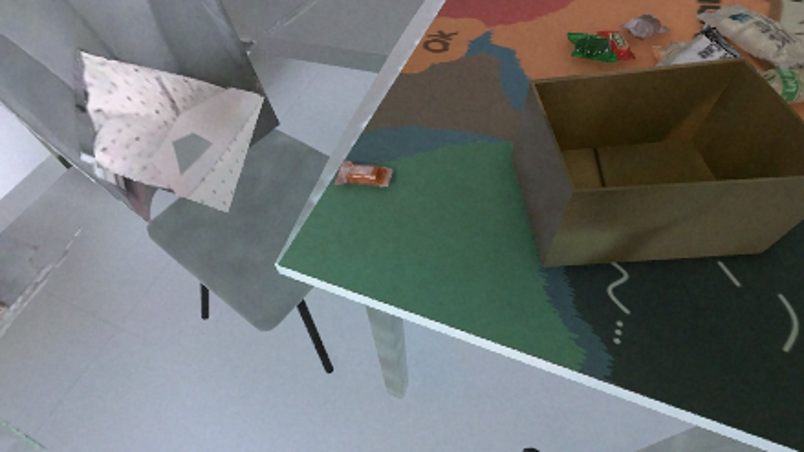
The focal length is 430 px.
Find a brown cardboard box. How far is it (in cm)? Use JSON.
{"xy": [665, 200], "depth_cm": 32.6}
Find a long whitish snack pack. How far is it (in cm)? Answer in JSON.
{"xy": [748, 26], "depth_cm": 52.1}
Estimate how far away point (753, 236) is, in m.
0.363
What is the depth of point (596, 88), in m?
0.407
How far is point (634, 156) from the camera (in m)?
0.457
